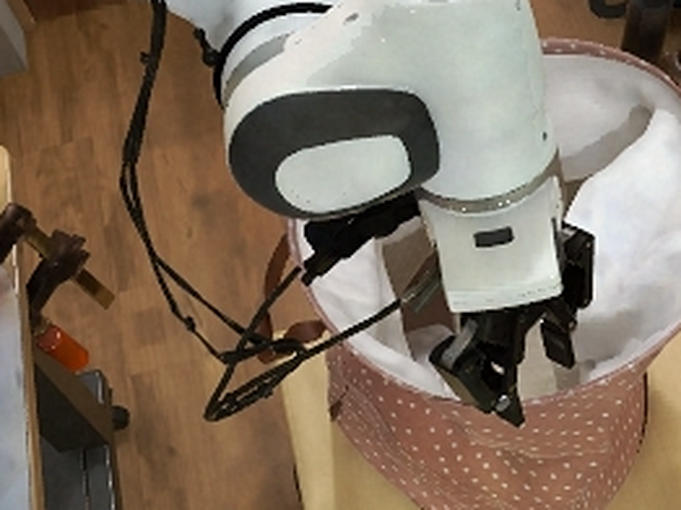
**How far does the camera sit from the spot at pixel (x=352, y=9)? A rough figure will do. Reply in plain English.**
Somewhere near 23 inches.

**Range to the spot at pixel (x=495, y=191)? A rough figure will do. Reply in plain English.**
About 25 inches.

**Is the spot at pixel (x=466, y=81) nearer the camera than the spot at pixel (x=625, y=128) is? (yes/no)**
Yes

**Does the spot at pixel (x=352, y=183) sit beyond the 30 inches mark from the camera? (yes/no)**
No

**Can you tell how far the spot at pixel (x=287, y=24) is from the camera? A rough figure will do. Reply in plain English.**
I'd say 25 inches.

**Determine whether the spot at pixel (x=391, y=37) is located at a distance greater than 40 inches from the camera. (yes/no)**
No

